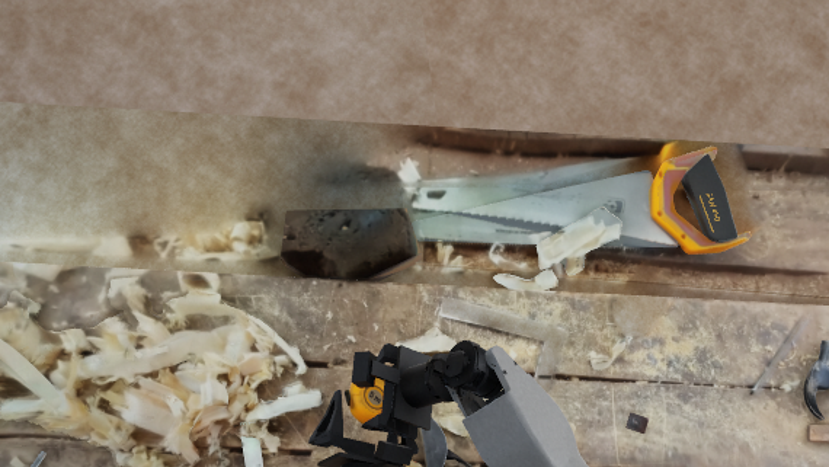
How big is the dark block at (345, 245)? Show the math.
True size ~ 20.4 cm
Edges: (282, 246), (418, 244)
Size in the image = sqrt((418 - 282)**2 + (246 - 244)**2) = 136 px
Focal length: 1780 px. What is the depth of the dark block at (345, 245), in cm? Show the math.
Distance = focal length * true size / size in the image = 1780 * 20.4 / 136 = 267.0 cm
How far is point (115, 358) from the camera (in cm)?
260.4
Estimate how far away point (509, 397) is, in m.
2.267
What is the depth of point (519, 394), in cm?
227.9
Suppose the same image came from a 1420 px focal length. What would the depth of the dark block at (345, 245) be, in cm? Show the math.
Distance = focal length * true size / size in the image = 1420 * 20.4 / 136 = 213.0 cm
